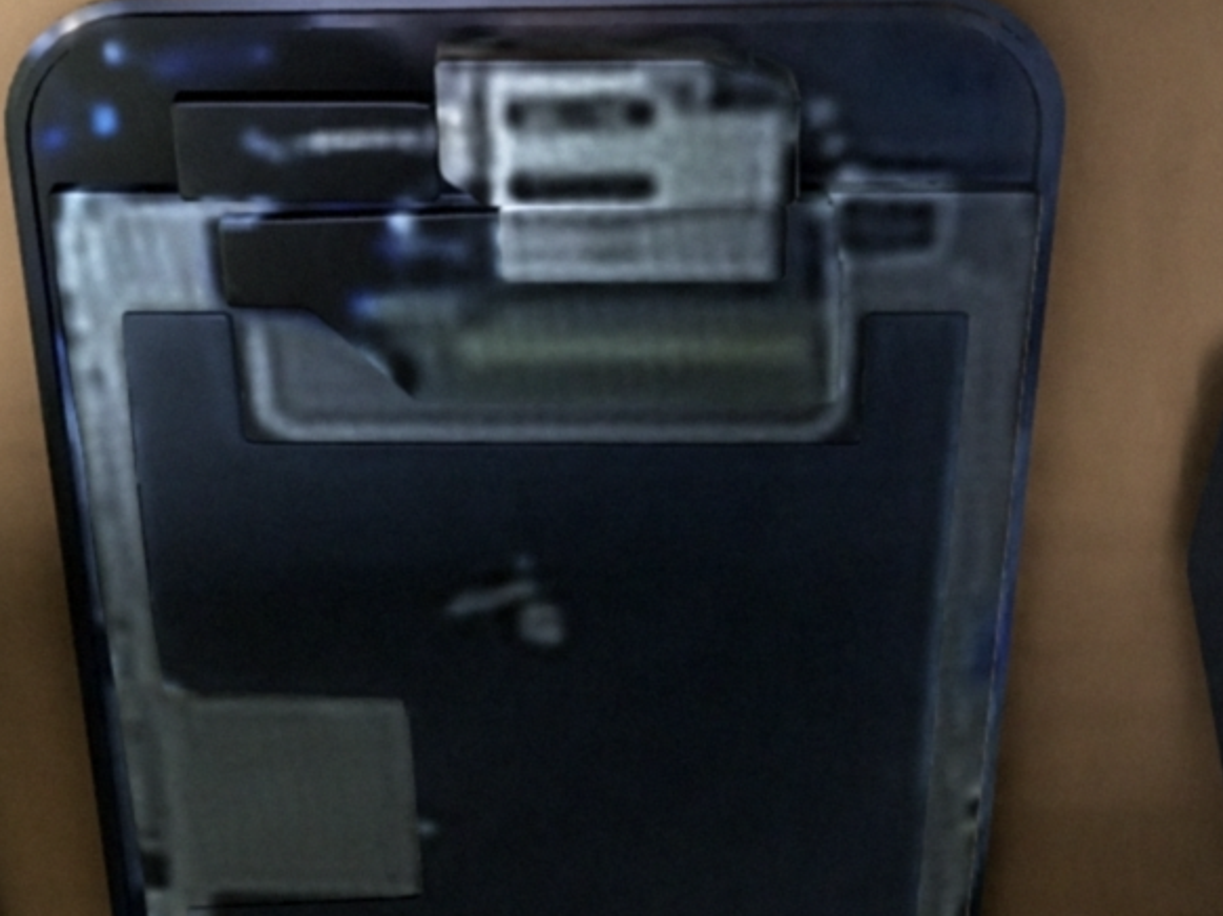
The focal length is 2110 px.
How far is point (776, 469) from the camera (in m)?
0.137
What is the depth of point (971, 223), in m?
0.129
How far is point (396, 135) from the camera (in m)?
0.127
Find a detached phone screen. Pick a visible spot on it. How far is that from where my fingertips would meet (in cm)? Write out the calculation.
Where the fingertips would meet: at (514, 493), depth ≈ 13.1 cm
Detached phone screen: at (654, 286), depth ≈ 13.0 cm
Forward = object depth − fingertip depth = 13.0 − 13.1 = -0.1 cm
Right of the fingertips ≈ 0.9 cm
Down from the fingertips ≈ -1.3 cm
Distance = √(forward² + right² + down²) = √((-0.1)² + 0.9² + (-1.3)²) = 1.6 cm
